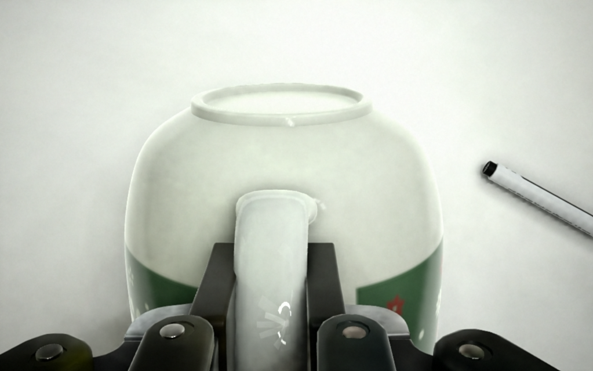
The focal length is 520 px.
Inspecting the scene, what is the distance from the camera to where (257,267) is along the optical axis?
113mm

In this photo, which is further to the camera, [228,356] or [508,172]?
[508,172]

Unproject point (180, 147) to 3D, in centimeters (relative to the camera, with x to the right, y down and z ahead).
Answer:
(-3.5, -1.1, 15.8)

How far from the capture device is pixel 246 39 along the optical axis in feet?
0.983

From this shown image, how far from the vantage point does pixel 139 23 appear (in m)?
0.299

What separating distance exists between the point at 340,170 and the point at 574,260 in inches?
8.10

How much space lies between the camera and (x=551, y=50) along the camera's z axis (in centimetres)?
30.5

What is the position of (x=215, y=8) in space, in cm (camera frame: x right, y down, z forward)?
(-4.7, -10.1, 30.1)

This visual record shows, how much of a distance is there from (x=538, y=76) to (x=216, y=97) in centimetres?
20.3

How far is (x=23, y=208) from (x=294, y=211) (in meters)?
0.218

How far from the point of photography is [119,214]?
28.4 centimetres

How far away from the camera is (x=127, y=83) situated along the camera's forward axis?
0.294 meters

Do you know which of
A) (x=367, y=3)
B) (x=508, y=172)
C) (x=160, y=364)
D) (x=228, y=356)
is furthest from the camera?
(x=367, y=3)

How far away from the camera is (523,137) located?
0.297 metres

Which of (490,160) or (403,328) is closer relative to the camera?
(403,328)

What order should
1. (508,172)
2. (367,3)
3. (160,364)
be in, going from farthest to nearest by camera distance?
(367,3)
(508,172)
(160,364)

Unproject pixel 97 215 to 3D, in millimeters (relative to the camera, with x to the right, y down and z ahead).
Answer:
(-108, 16, 284)

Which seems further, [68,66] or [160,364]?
[68,66]

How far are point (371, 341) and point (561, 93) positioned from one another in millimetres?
270

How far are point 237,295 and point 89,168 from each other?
20.5 cm

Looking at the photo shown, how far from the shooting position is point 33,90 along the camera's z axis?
0.957 feet

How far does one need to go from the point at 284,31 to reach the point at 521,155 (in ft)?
0.499

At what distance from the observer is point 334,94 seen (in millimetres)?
200
